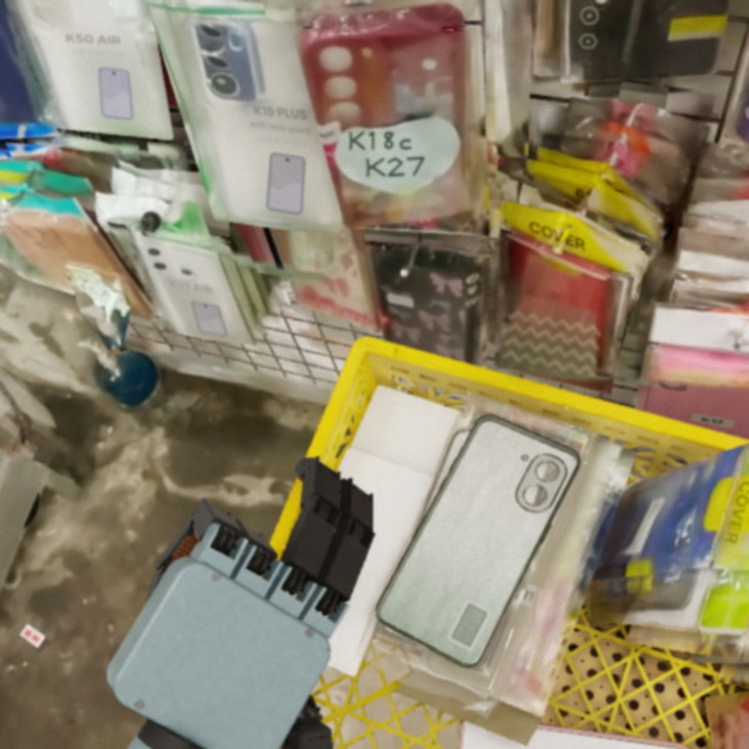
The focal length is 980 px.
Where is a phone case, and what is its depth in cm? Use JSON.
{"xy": [469, 559], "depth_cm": 69.1}
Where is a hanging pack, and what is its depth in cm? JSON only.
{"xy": [565, 308], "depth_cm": 80.2}
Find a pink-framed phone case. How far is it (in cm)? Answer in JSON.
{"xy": [587, 733], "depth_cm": 73.3}
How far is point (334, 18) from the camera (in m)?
0.492
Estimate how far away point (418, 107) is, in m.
0.540
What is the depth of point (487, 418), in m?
0.721
